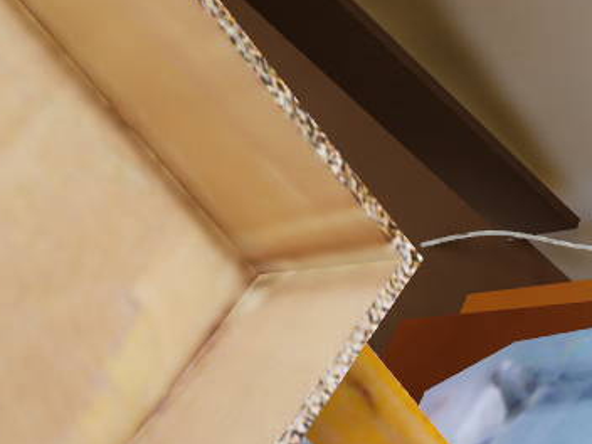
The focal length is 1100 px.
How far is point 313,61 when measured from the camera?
1081 mm

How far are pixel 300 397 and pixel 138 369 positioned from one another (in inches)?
2.21

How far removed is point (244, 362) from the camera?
0.899ft

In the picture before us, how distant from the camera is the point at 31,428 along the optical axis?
0.857ft

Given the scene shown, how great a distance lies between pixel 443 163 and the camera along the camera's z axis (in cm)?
113.8

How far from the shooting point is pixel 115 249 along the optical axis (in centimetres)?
28.4

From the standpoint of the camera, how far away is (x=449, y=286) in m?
1.151

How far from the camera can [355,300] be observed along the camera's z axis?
265mm

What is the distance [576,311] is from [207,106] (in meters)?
0.713

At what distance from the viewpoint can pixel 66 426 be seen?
26.7cm

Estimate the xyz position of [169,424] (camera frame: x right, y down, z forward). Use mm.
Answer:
(-31, 50, 272)

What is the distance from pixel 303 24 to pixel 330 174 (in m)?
0.798

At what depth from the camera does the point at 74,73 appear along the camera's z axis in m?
0.285

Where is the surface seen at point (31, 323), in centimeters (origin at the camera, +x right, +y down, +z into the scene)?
(-6.5, 2.5, 26.6)

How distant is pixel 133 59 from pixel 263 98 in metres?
0.038

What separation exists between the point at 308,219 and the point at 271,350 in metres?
0.034

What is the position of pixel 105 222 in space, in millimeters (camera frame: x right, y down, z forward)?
(-49, 0, 283)

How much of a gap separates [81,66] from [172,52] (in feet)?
0.121
